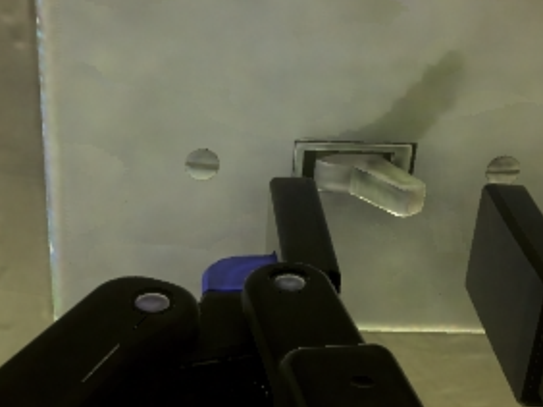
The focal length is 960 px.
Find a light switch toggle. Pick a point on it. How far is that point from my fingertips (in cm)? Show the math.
Where the fingertips would meet: at (390, 229), depth: about 17.2 cm
Light switch toggle: at (386, 176), depth: about 18.6 cm
Forward = object depth - fingertip depth = 18.6 - 17.2 = 1.4 cm
Right of the fingertips: about 0.2 cm
Down from the fingertips: about -1.1 cm
Total distance = sqrt(forward^2 + right^2 + down^2) = sqrt(1.4^2 + 0.2^2 + (-1.1)^2) = 1.8 cm
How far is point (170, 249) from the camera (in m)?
0.20
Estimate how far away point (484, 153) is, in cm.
19.3
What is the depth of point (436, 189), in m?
0.20
